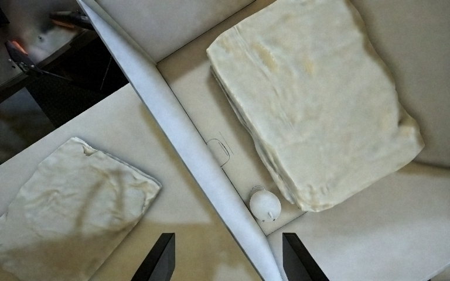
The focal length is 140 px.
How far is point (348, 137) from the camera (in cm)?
20.6
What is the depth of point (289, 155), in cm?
20.1
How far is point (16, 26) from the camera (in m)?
0.31
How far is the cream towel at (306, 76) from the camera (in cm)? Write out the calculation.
Physical span ≈ 29.0 cm
Opposite edges: (266, 6), (369, 186)
Apparent span = sqrt((369 - 266)^2 + (186 - 6)^2) = 207 px
Distance from the camera = focal length * physical span / apparent span = 140 * 29.0 / 207 = 19.6 cm
